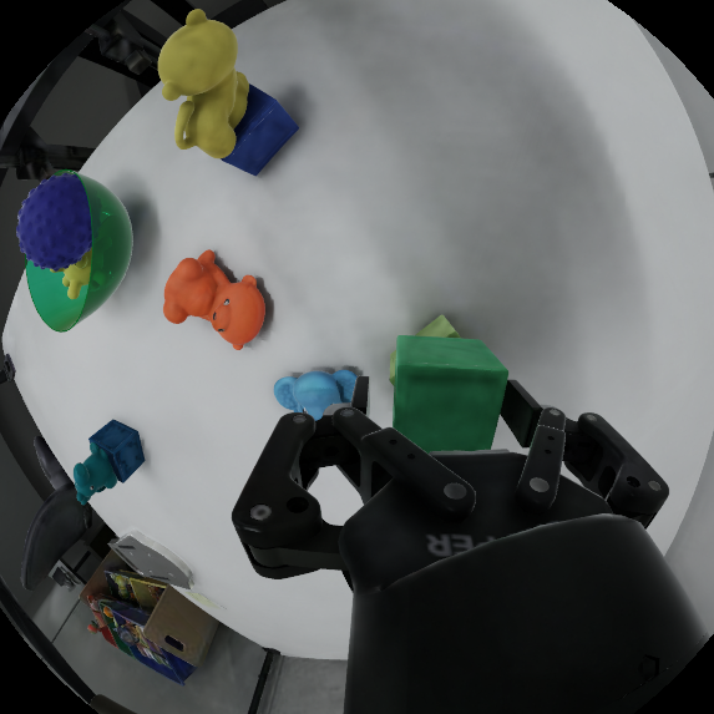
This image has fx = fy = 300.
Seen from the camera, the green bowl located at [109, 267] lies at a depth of 19 centimeters.
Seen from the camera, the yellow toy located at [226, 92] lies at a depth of 11 centimeters.
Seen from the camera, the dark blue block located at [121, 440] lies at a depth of 29 centimeters.
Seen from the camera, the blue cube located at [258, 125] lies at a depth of 15 centimeters.
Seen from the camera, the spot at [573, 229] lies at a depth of 19 centimeters.
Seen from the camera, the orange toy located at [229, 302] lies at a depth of 21 centimeters.
